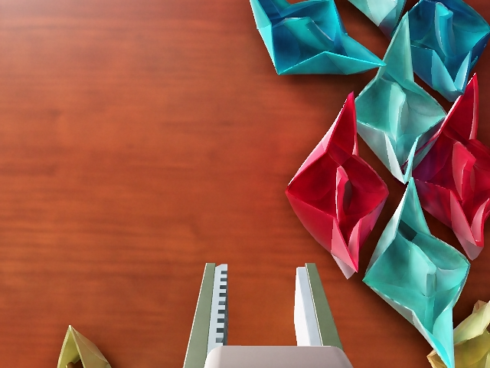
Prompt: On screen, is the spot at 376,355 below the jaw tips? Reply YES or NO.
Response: YES

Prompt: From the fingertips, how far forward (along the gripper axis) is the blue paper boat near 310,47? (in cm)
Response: around 10 cm

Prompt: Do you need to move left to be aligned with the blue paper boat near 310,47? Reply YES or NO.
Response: NO

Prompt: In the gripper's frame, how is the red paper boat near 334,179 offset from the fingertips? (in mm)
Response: right by 34 mm, up by 19 mm, forward by 57 mm

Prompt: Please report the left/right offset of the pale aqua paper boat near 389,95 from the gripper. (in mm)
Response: right by 60 mm

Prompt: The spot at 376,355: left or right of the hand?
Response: right

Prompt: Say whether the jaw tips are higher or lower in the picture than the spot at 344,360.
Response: higher

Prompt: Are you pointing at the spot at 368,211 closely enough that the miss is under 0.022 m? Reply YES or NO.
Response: NO

